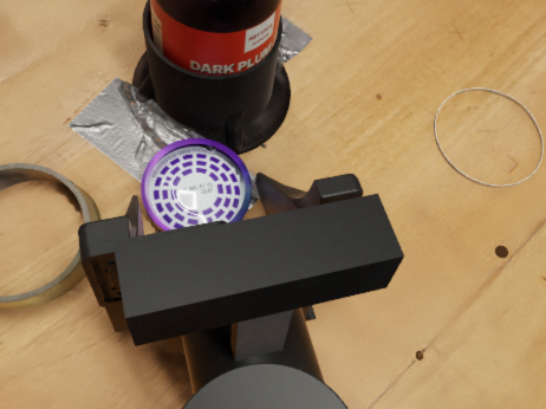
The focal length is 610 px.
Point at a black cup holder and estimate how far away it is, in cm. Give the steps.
Position in the image: (145, 104)
Endpoints: (143, 55), (270, 137)
Apparent size = √((270 − 143)² + (137 − 55)²) = 151 px
Physical size ≈ 10.3 cm
Depth = focal length × physical size / apparent size = 610 × 10.3 / 151 = 41.6 cm
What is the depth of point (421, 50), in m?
0.450
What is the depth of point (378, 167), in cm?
40.6
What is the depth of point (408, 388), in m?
0.350
